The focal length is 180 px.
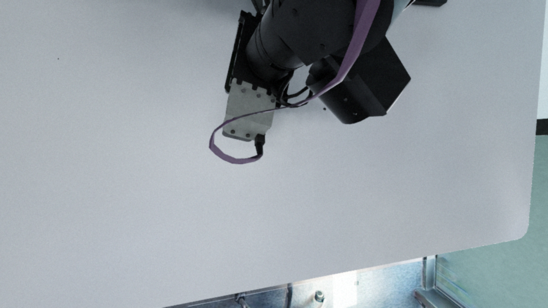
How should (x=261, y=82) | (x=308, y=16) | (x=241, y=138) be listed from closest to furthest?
(x=308, y=16), (x=261, y=82), (x=241, y=138)

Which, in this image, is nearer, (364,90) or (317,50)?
(317,50)

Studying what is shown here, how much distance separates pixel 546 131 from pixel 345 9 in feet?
4.426

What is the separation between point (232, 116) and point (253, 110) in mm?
28

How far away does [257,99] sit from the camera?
228 mm

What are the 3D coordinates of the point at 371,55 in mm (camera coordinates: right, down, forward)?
(72, -72, 132)

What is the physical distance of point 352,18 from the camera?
0.074m

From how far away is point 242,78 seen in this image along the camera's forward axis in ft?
0.719

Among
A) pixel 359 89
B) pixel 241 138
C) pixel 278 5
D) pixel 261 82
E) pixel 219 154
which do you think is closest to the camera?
pixel 278 5

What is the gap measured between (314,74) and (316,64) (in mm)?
14

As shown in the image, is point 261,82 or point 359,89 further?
point 261,82

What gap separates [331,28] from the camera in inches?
3.33

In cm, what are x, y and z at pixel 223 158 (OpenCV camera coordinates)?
(-4.9, 0.4, 17.5)

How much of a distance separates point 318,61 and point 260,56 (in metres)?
0.058

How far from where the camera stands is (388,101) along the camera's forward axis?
14.6cm

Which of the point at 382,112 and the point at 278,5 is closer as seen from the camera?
the point at 278,5

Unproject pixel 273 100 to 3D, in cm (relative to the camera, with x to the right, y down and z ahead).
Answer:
(0.0, -7.1, 23.6)

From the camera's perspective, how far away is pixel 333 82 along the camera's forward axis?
0.076 m

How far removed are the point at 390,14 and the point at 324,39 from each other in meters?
0.031

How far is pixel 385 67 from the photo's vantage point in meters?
0.138

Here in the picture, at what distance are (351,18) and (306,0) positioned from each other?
0.074 ft

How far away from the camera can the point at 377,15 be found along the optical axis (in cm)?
7.3

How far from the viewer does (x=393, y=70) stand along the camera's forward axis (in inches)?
5.55
